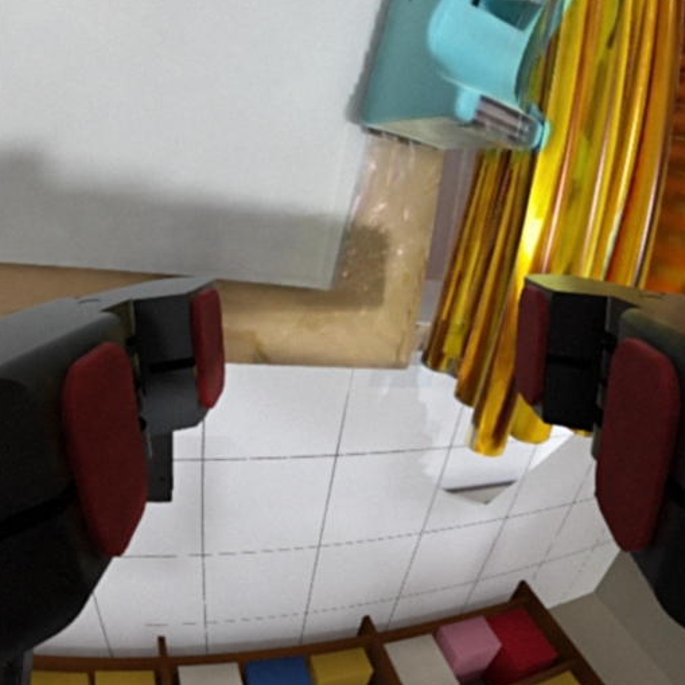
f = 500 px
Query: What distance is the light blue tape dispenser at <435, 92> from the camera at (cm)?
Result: approx. 16.9 cm
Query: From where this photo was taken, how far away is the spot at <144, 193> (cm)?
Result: approx. 20.4 cm
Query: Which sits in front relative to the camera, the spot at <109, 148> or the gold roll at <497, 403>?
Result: the spot at <109, 148>
